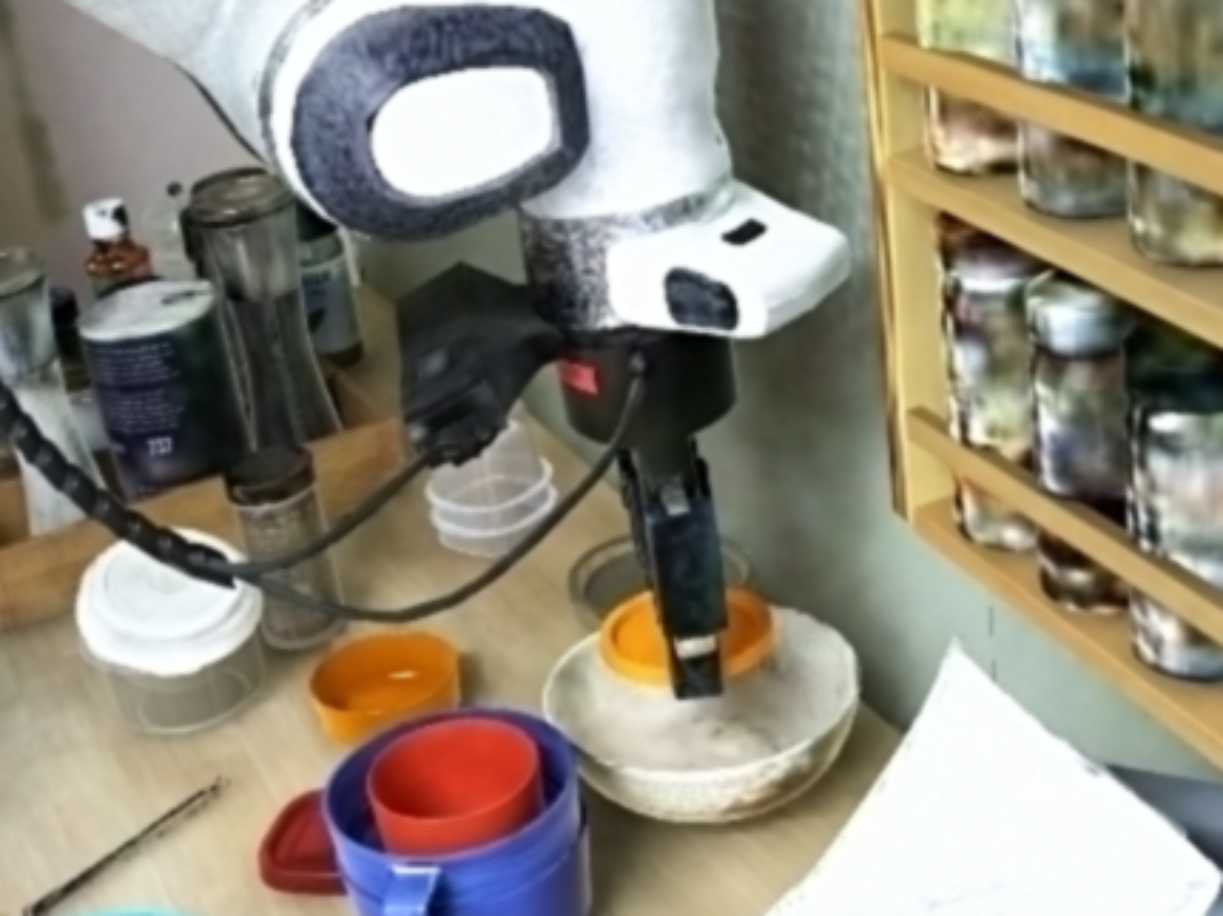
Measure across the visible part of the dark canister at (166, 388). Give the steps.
Real size ≈ 12.8 cm
Edge pixels: (139, 284), (191, 483)
Apparent size = √((191 − 139)² + (483 − 284)²) = 206 px
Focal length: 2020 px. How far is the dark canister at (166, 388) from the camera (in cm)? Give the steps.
Distance = focal length × real size ÷ apparent size = 2020 × 12.8 ÷ 206 = 125.5 cm
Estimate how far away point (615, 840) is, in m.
0.91
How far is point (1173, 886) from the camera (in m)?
0.57
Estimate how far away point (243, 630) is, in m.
1.03
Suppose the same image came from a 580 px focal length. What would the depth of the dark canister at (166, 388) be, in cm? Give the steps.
Distance = focal length × real size ÷ apparent size = 580 × 12.8 ÷ 206 = 36.0 cm
